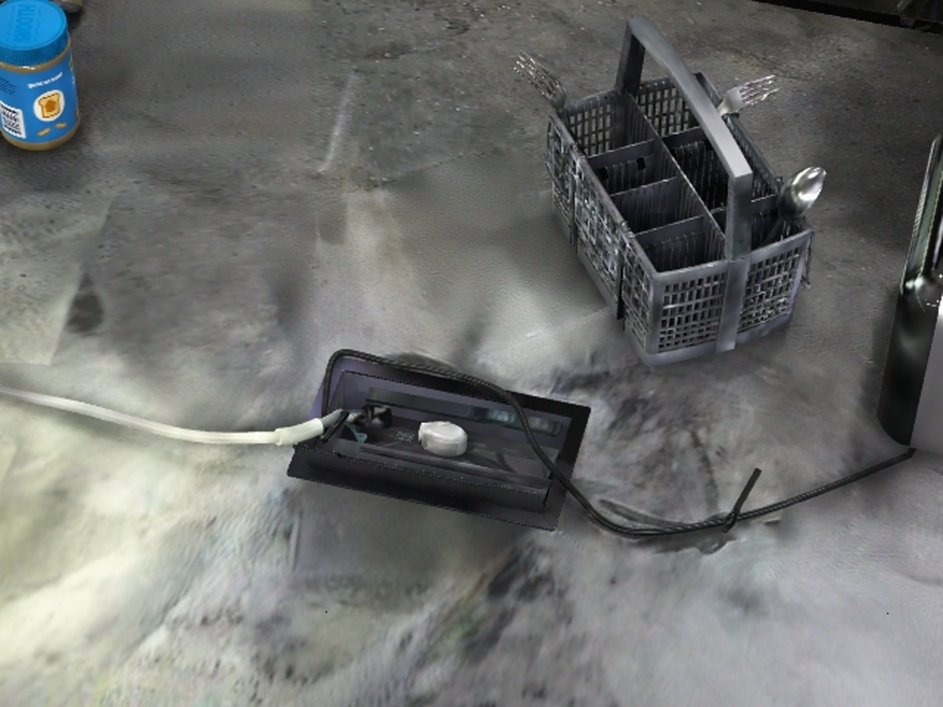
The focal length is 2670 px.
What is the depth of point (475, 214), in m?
2.403
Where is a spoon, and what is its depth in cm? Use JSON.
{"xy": [797, 195], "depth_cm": 224.1}
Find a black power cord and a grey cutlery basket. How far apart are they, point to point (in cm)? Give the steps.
Black power cord: pixel (735, 517), depth ≈ 217.2 cm
Grey cutlery basket: pixel (649, 265), depth ≈ 220.1 cm
Gap across the image ≈ 21.8 cm
Depth gap = 220.1 - 217.2 = 2.9 cm
Straight-line distance = √(gap across the image² + depth gap²) = √(21.8² + 2.9²) = 22.0 cm
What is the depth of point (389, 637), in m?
2.088
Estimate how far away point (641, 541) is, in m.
2.162
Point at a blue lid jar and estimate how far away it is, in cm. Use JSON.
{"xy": [46, 96], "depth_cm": 238.4}
